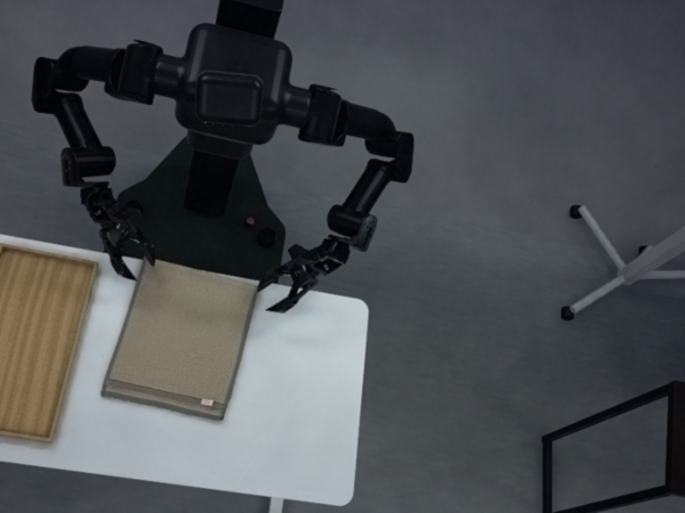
Q: which is deeper the spot at [258, 411] or the spot at [449, 299]
A: spot at [449, 299]
Q: What distance is the brown towel located at [196, 337] from the camera at, in m? Digits only.
A: 2.30
Q: Measure how far the wooden tray located at [85, 308] and the brown towel located at [196, 337] are from each other. In m, please. Digits only.
A: 0.31
Q: Now find how far the spot at [449, 299] is from the spot at [258, 411]. In m, please. Digits only.
A: 1.39
Q: how far the spot at [85, 407] from the spot at [371, 318]
In m, please. Digits only.
A: 1.42
